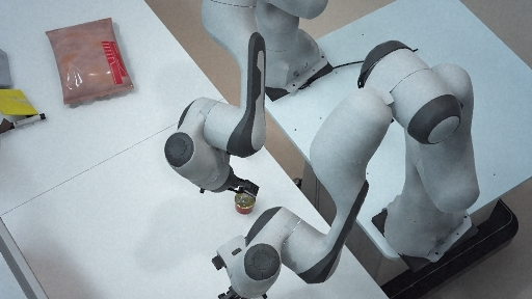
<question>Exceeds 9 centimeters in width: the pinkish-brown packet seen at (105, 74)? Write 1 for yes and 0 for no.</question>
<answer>1</answer>
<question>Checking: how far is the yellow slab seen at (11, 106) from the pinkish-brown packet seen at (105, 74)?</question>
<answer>26 centimeters</answer>
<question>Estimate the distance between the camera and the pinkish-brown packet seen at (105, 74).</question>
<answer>233 centimeters</answer>
